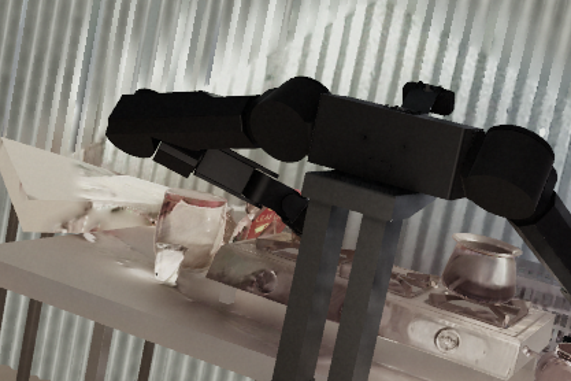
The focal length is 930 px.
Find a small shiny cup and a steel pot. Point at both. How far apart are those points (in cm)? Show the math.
Small shiny cup: at (165, 256), depth ≈ 230.5 cm
Steel pot: at (482, 269), depth ≈ 208.9 cm
Offset in the image plane ≈ 76.8 cm
Depth offset = 230.5 - 208.9 = 21.6 cm
Straight-line distance = sqrt(offset in the image plane^2 + depth offset^2) = sqrt(76.8^2 + 21.6^2) = 79.8 cm
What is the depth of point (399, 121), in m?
1.494
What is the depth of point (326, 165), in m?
1.543
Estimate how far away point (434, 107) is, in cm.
162.9
